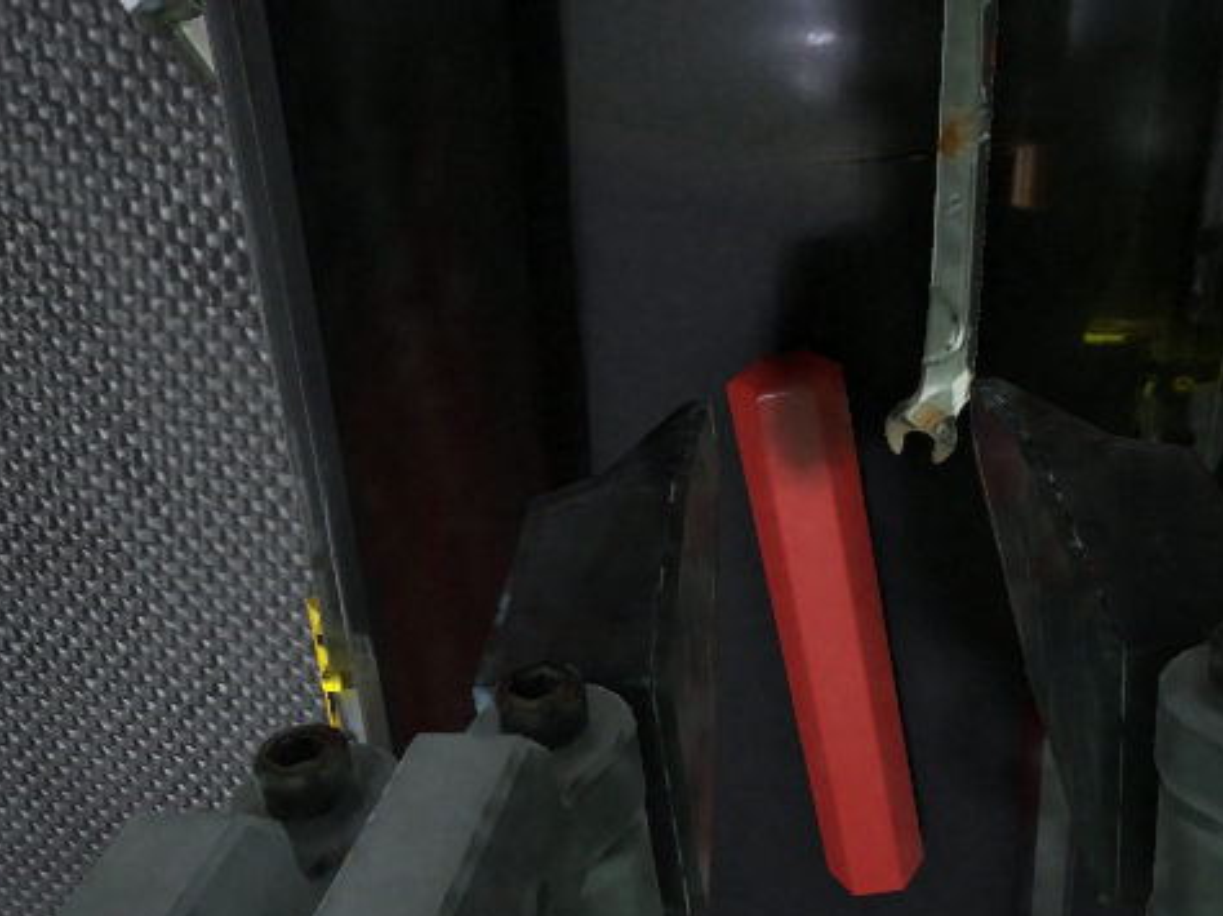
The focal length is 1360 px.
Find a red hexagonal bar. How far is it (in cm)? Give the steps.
Pixel: (832, 548)
Opposite edges: (779, 631), (882, 613)
Size in the image = sqrt((882 - 779)**2 + (631 - 613)**2) = 105 px
Real size ~ 2.4 cm
Distance = focal length * real size / size in the image = 1360 * 2.4 / 105 = 31.1 cm
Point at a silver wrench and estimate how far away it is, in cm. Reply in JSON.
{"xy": [966, 233], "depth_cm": 28.0}
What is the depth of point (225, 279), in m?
0.299
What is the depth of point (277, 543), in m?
0.331
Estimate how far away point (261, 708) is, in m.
0.355
